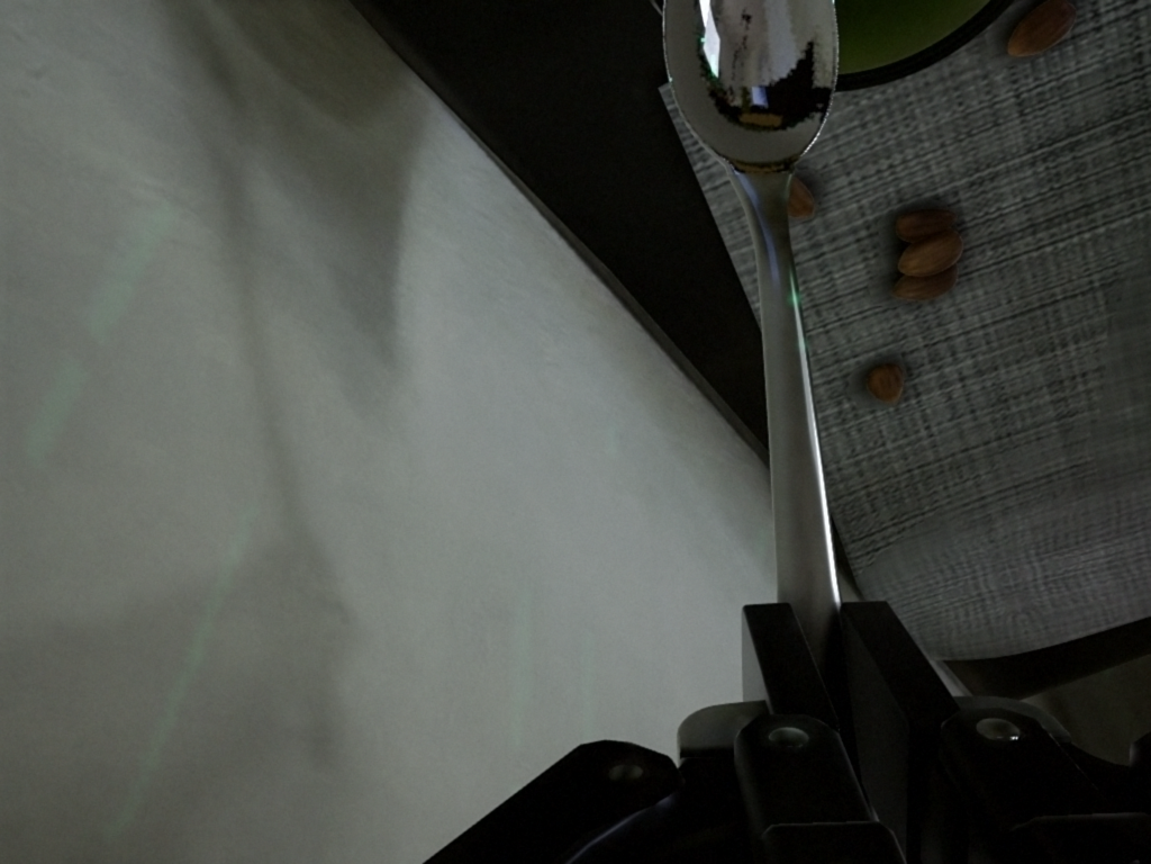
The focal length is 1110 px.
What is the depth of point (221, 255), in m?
0.233
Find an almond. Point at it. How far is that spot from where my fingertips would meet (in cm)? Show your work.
Where the fingertips would meet: pixel (811, 664), depth ≈ 16.7 cm
Almond: pixel (915, 261), depth ≈ 38.1 cm
Ahead = object depth - fingertip depth = 38.1 - 16.7 = 21.4 cm
Right of the fingertips ≈ 8.1 cm
Down from the fingertips ≈ -9.3 cm
Distance = sqrt(ahead^2 + right^2 + down^2) = sqrt(21.4^2 + 8.1^2 + (-9.3)^2) = 24.7 cm
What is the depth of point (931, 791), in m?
0.127
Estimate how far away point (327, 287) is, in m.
0.260
